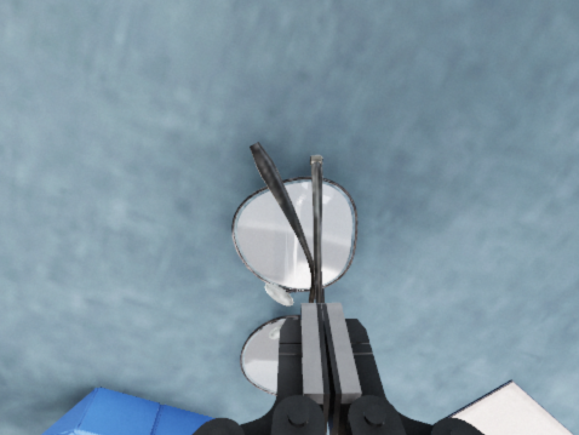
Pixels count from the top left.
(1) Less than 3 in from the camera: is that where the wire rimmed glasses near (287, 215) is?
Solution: No
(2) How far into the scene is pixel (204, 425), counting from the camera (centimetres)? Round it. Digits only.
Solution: 8
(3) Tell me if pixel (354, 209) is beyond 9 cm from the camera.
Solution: Yes
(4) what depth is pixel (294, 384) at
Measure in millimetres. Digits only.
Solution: 100
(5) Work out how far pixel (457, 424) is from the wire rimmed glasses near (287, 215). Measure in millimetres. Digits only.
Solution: 77
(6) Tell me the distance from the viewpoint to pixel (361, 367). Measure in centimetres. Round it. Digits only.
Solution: 11
